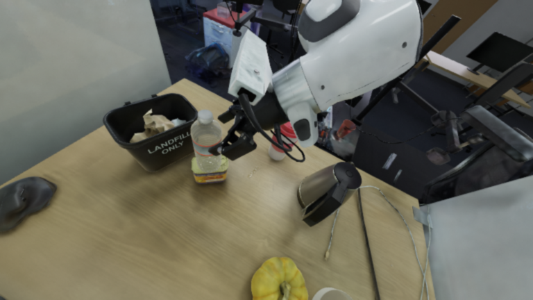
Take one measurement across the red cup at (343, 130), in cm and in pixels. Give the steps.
Real size ≈ 10.2 cm
Edge pixels: (338, 136), (352, 122)
Size in the image = √((352 - 338)² + (136 - 122)²) = 20 px
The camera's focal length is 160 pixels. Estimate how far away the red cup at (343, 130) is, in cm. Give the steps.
Distance from the camera = focal length × real size / size in the image = 160 × 10.2 / 20 = 81.6 cm
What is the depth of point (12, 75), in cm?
38.8
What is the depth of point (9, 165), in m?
0.45
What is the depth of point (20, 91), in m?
0.41
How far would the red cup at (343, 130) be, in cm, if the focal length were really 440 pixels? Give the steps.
Distance from the camera = focal length × real size / size in the image = 440 × 10.2 / 20 = 224.4 cm
